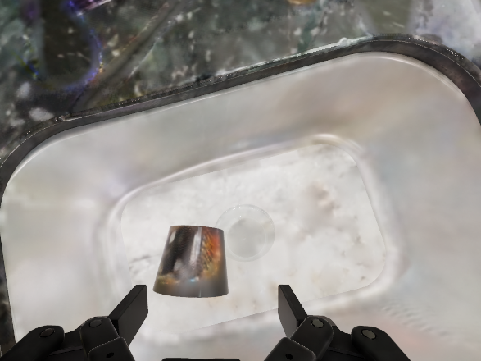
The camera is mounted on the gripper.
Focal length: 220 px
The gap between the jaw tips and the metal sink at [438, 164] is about 28.6 centimeters.
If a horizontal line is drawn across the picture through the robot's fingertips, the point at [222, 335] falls below it.
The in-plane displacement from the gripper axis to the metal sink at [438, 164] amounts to 24.8 centimeters to the right and 9.5 centimeters up.
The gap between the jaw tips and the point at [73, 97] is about 21.1 centimeters.
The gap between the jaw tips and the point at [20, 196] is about 22.8 centimeters.
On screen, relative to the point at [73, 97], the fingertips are lower.
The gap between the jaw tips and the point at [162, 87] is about 17.9 centimeters.
